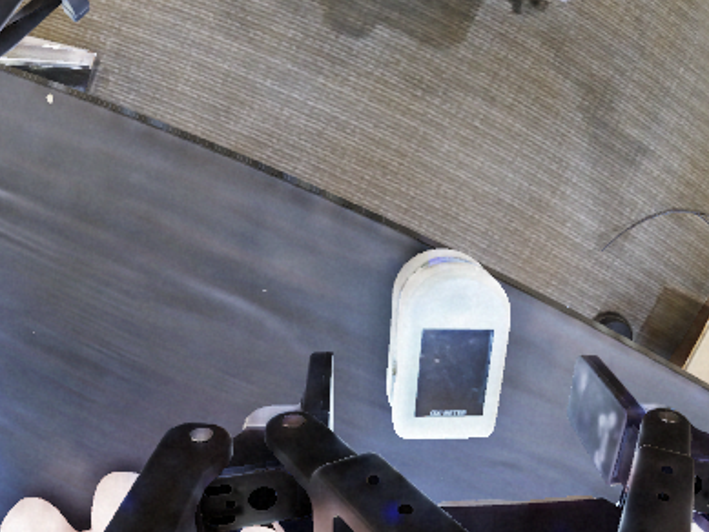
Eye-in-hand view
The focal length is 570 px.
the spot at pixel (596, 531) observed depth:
82 mm.
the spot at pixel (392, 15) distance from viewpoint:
851 mm.
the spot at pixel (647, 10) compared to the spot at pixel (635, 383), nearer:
The spot at pixel (635, 383).
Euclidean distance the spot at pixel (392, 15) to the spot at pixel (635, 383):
775 mm.
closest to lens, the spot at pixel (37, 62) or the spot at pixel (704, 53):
The spot at pixel (37, 62).
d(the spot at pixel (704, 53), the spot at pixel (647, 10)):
134 mm.
